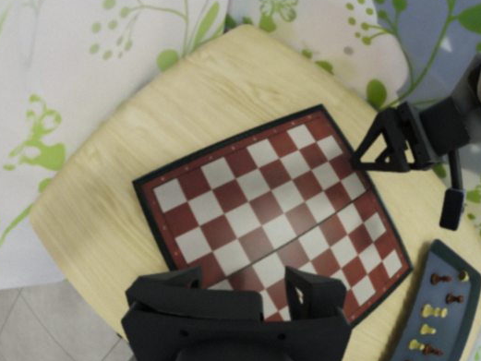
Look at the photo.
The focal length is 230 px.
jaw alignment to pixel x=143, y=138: left: 0.161 m and up: 0.123 m
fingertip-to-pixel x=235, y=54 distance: 0.397 m
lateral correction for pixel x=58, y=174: left: 0.307 m
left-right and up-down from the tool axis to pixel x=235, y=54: left: 0.027 m and up: 0.293 m
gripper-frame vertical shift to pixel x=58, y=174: up: 0.076 m
